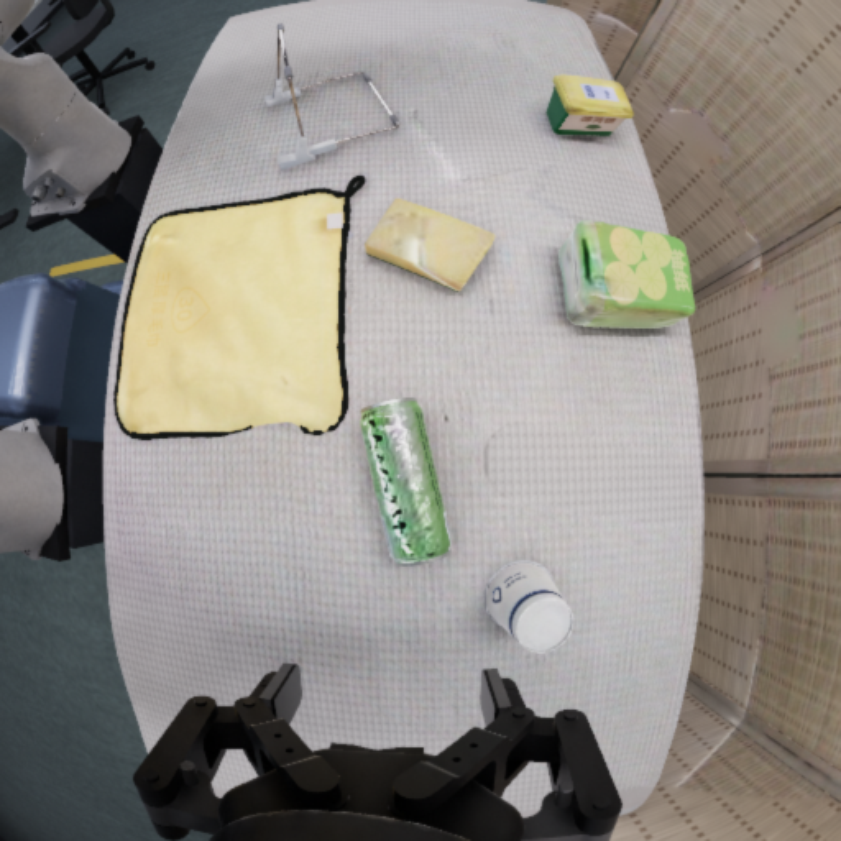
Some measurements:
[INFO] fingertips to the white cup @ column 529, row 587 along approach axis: 6.2 in
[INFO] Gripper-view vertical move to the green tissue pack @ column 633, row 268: up
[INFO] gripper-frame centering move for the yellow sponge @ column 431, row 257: right 1.0 in / up 12.0 in
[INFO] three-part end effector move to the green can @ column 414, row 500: right 0.4 in / up 3.0 in / forward 6.1 in
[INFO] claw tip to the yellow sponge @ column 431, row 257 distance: 14.1 in
